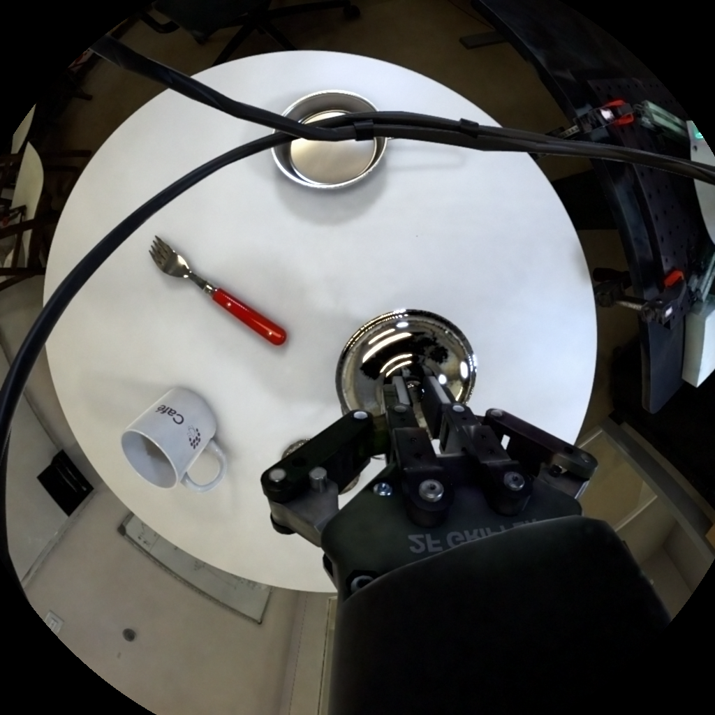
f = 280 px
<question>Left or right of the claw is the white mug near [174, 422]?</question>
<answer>left</answer>
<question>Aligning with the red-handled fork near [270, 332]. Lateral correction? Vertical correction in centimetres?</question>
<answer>11.6 to the left / 1.3 up</answer>
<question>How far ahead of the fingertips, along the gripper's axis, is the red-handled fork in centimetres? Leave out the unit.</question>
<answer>9.6</answer>
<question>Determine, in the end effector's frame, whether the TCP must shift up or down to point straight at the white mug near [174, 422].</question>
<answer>down</answer>
